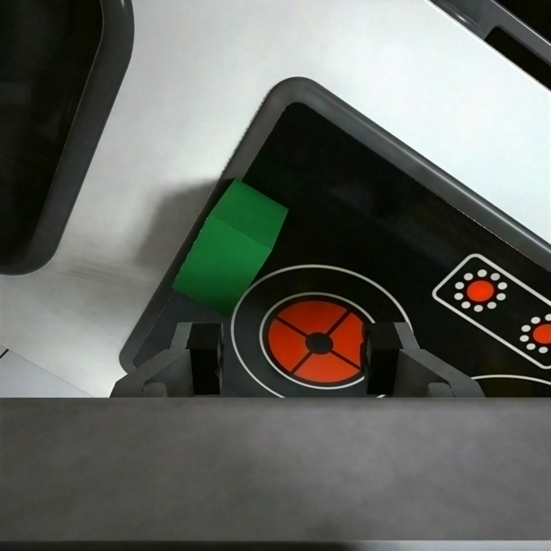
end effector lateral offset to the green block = left: 22 mm
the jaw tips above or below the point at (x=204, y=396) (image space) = above
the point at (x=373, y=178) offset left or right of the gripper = right: 33 mm
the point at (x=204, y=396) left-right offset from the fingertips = left: 46 mm
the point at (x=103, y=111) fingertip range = 122 mm
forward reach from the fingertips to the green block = 27 mm
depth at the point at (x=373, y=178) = 201 mm
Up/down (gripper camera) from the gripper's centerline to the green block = up
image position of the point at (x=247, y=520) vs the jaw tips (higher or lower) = lower
